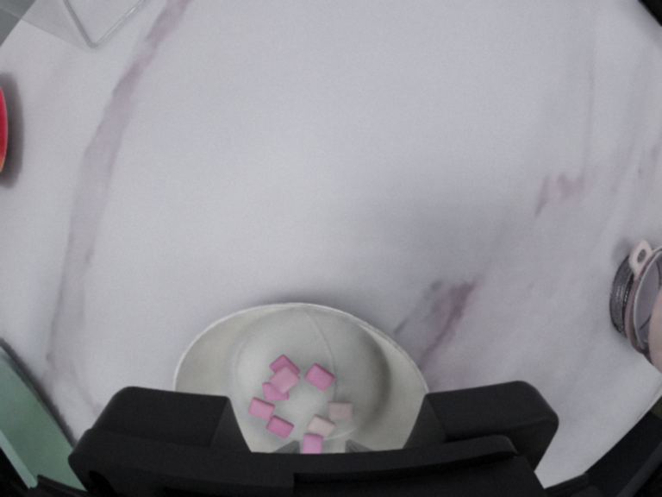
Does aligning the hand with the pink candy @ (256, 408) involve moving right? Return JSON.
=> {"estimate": false}
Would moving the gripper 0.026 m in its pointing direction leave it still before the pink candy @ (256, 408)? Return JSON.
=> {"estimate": true}
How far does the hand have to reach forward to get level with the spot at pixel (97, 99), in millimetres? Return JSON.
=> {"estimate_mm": 99}
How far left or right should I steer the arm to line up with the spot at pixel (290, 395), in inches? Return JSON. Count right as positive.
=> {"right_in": -0.7}
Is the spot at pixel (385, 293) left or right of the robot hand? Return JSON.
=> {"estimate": "right"}
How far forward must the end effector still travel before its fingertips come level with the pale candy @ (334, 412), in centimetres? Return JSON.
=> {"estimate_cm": 3.8}
